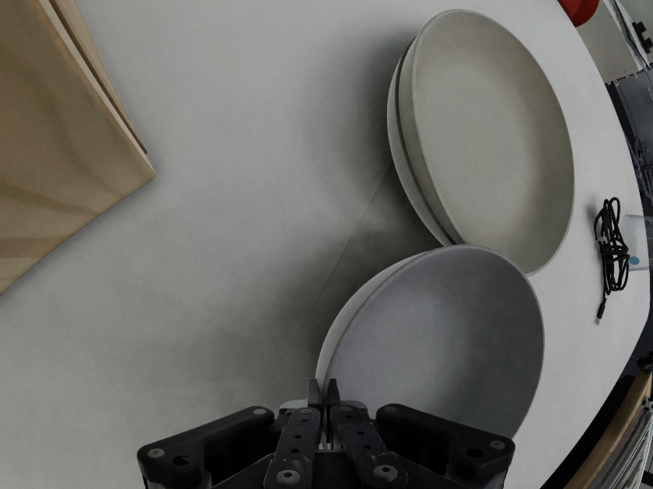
If I'm looking through this camera, how far away is the beige plate @ x=519, y=204? In m, please. -> 0.275 meters
Checking: how far is the spot at x=567, y=220 from my camera right now? In m, please. -> 0.253 meters
Is the spot at x=581, y=18 more distant from the camera than 0.31 meters? Reply YES or NO. -> YES
What depth does the camera see the spot at x=616, y=376 at? In m, please. -> 0.387 meters
From where this photo was taken, how far away is the black coiled cable @ x=609, y=261? In m, please. -> 0.329 meters
Quick one: depth of the spot at x=196, y=73? In m, please. -> 0.196 meters
From the camera, how far is the spot at x=471, y=345? In m, please. -> 0.241 meters
i need the depth for the spot at x=167, y=434
In m, please. -> 0.180 meters
